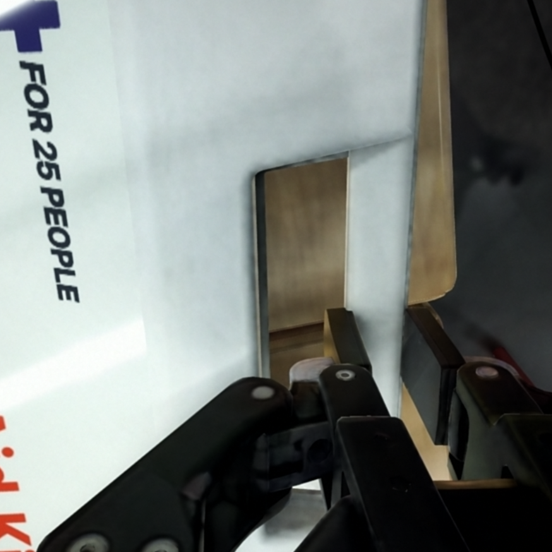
(1) If you measured from the camera, would the spot at (206, 359) or the spot at (231, 518) be closer?
Solution: The spot at (231, 518)
(2) Distance of the spot at (107, 447) from the lens?
Solution: 5.7 inches
(3) Tell me the distance from the camera to the spot at (50, 331).
Solution: 5.3 inches
(4) Distance from the spot at (213, 204) to the spot at (206, 359)?
Solution: 1.5 inches
(5) Depth reading at the spot at (48, 107)?
Solution: 4.6 inches
(6) How far does the camera sit from the spot at (213, 204)?
Solution: 5.1 inches
(7) What's the distance from my viewpoint to the spot at (317, 131)?
Solution: 5.2 inches
